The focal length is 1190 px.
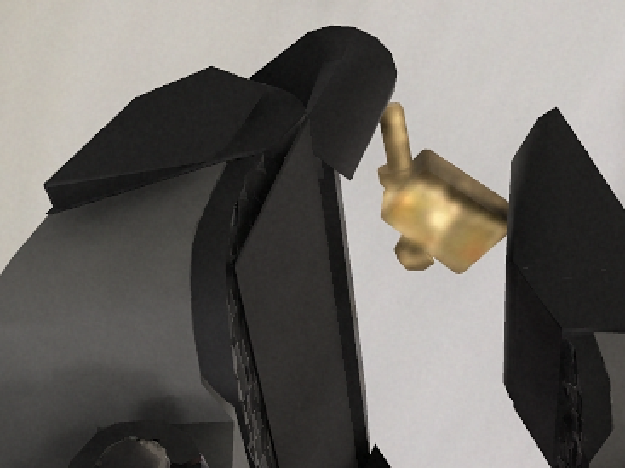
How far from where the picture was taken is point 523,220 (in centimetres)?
11.3

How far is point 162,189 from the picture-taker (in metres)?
0.09

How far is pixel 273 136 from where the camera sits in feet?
0.30

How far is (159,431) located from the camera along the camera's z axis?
0.08 metres

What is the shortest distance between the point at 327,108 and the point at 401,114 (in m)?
0.03

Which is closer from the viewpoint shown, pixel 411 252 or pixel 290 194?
pixel 290 194

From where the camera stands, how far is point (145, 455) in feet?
0.26

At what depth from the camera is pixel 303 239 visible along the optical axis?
100 millimetres

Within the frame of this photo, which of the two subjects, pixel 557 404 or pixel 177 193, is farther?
pixel 557 404

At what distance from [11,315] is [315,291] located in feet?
0.09

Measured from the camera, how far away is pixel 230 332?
87mm

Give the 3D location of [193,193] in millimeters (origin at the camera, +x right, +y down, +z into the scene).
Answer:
(-9, -3, 89)

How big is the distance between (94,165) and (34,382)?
0.63 inches

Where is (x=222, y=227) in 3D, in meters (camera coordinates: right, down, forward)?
(-0.007, -0.001, 0.088)

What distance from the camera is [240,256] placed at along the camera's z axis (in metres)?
0.09

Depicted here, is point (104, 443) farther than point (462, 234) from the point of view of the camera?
No
